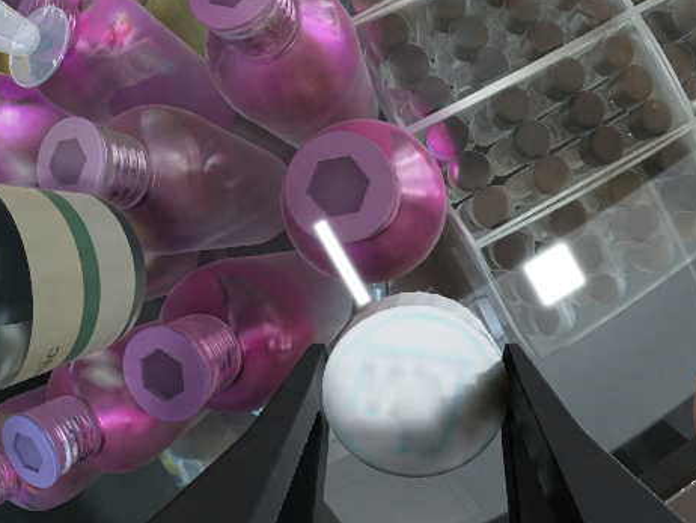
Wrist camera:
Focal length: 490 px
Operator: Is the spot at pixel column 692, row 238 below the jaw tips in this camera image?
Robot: no
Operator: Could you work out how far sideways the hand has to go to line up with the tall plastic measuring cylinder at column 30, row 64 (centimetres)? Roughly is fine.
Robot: left 14 cm
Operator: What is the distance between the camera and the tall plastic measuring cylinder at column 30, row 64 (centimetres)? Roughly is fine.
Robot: approximately 14 cm
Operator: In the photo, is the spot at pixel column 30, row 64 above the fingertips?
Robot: yes
